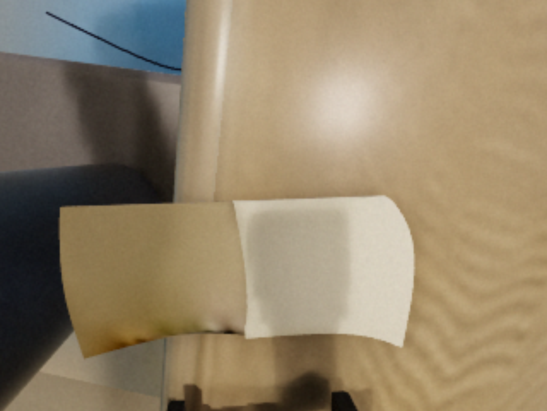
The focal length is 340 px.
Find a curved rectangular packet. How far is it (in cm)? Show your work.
Position in the image: (305, 288)
Opposite edges: (63, 283), (413, 270)
Size in pixels = √((413 − 63)² + (283 − 270)²) = 350 px
Physical size ≈ 17.2 cm
Distance = focal length × physical size / size in pixels = 340 × 17.2 / 350 = 16.7 cm
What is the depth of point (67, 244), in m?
0.17
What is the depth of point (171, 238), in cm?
16.6
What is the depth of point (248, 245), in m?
0.17
